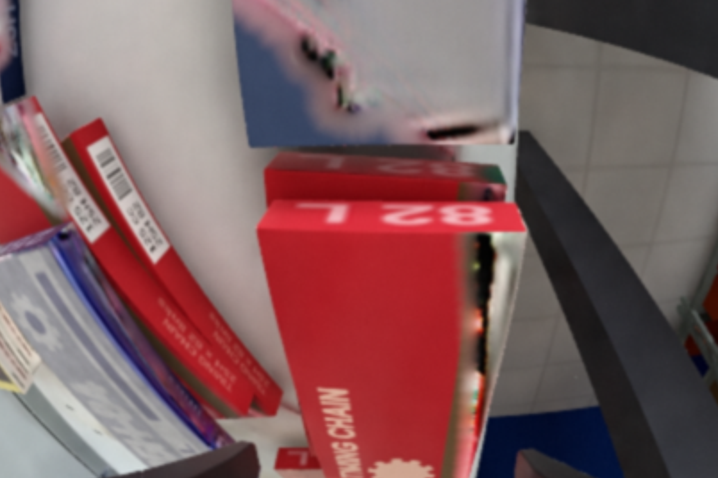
- How far should the end effector advance along its axis to be level with the spot at (x=425, y=450) in centimeters? Just the number.
= 3.0
- Does reaching the spot at (x=327, y=452) mean moving the hand left or right?
= left
- In this camera frame, is the spot at (x=175, y=266) above or below where the gripper is pointing, i.e. should it move up or down?
= up
- How far must I translate sideways so my jaws align with the spot at (x=425, y=450) in centimeters? Just the number. Use signs: + is left.
= -1.2
- Operator check: the spot at (x=175, y=266) left or right of TCP?
= left
- How far forward, along the gripper's axis, is the spot at (x=327, y=452) from the tips of the jaws in centimeters? Just the number.
= 3.2
- how far away is the spot at (x=175, y=266) from the camera in this shot
[centimeters] Just the number.
= 12.5
